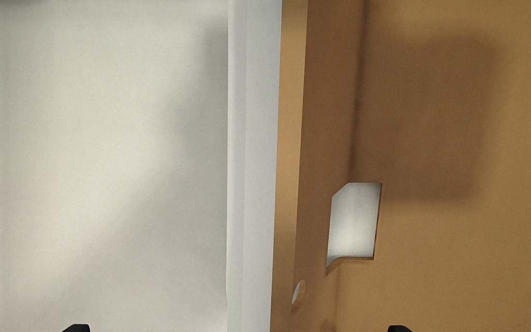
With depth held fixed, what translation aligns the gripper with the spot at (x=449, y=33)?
7.6 cm to the right, then 2.8 cm up
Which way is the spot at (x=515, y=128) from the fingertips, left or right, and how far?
10.6 cm to the right
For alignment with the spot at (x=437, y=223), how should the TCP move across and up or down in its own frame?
8.0 cm to the right, then 5.2 cm down
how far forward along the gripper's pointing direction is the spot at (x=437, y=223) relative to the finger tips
13.5 cm
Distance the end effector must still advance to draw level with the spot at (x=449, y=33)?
13.6 cm
